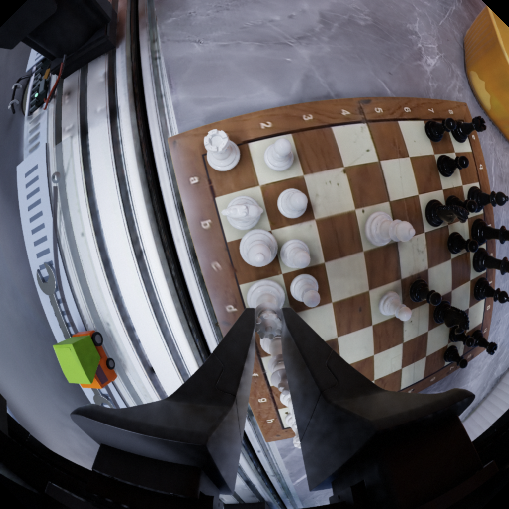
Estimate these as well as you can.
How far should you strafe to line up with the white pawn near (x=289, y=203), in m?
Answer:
right by 0.012
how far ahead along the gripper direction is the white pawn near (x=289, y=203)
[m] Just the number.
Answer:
0.029
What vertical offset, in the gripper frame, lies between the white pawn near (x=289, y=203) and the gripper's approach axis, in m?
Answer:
up by 0.045
